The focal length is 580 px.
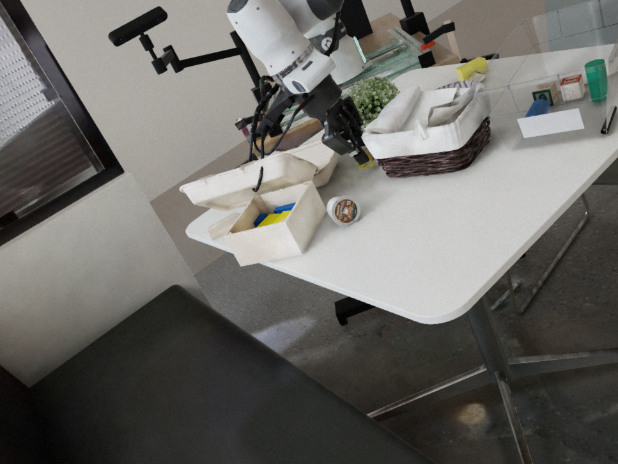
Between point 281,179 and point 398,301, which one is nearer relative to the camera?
point 398,301

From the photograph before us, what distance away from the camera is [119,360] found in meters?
1.407

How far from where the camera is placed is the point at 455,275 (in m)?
0.702

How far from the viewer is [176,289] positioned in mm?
1618

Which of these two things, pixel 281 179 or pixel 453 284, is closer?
pixel 453 284

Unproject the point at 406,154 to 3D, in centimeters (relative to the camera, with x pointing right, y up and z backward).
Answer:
(16.0, 12.7, -95.3)

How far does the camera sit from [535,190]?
2.583 ft

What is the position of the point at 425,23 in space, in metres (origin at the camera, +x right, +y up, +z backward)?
(0.400, 0.715, -1.991)

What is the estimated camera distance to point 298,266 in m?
0.889

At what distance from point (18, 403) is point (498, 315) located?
1286 millimetres

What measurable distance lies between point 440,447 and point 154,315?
801 mm

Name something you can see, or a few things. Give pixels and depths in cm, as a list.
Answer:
- folded white cloth (396, 106): 100.9 cm
- small white cup (337, 208): 91.8 cm
- clear storage bin (551, 103): 82.0 cm
- light box (257, 251): 94.1 cm

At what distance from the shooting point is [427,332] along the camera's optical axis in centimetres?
177.2

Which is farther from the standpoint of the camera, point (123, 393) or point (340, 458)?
point (123, 393)

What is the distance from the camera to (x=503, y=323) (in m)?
1.665

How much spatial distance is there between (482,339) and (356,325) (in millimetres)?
696

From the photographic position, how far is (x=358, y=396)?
1661 millimetres

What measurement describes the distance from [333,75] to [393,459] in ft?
3.503
